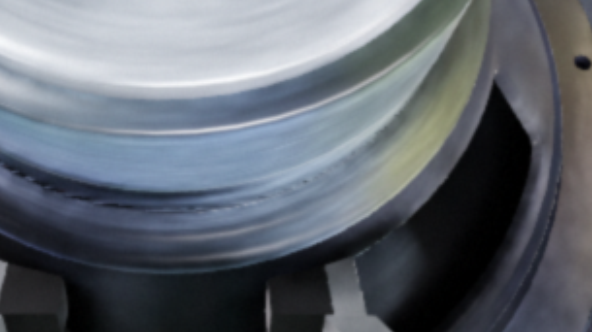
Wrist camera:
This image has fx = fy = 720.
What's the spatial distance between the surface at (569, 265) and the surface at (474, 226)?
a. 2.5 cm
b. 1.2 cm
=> a
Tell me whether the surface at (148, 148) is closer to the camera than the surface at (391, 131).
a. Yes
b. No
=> a
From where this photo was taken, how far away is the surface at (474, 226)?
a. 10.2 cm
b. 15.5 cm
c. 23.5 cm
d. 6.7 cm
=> b
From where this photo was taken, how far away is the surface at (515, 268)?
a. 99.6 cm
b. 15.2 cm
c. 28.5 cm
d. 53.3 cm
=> b
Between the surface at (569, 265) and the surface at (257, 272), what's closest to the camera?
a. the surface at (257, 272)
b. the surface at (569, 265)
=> a
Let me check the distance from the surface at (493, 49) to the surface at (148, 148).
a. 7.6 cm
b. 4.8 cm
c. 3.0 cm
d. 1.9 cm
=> a
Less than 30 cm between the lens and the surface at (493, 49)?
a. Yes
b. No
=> a
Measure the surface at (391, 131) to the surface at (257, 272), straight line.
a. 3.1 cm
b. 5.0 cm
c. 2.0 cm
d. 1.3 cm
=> a
